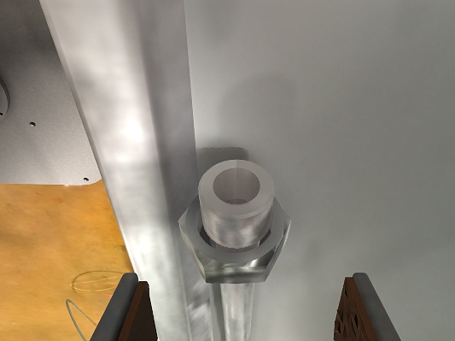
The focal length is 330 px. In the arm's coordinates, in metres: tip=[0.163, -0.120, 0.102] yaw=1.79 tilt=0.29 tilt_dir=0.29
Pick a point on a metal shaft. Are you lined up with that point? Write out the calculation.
Metal shaft: pixel (225, 187)
Spot straight below the gripper: (243, 222)
Error right in the image ≈ -0.007 m
Error up in the image ≈ -0.007 m (measured parallel to the ground, though from here the point appears above the landing spot)
Image right, in the arm's axes = (cos(yaw), sin(yaw)) = (cos(1.79), sin(1.79)) = (-0.217, 0.976)
Image up, in the arm's axes = (-sin(yaw), cos(yaw)) = (-0.976, -0.217)
Move = error right × image right + error up × image up = -0.007 × (-0.217, 0.976) + (-0.007) × (-0.976, -0.217) = (0.008, -0.005) m
Goal = tip + move = (0.163, -0.120) + (0.008, -0.005) = (0.171, -0.125) m
Distance to move = √(0.008² + (-0.005)²) = 0.009 m
Lined up (within 0.02 m)? 0.009 < 0.02, so yes
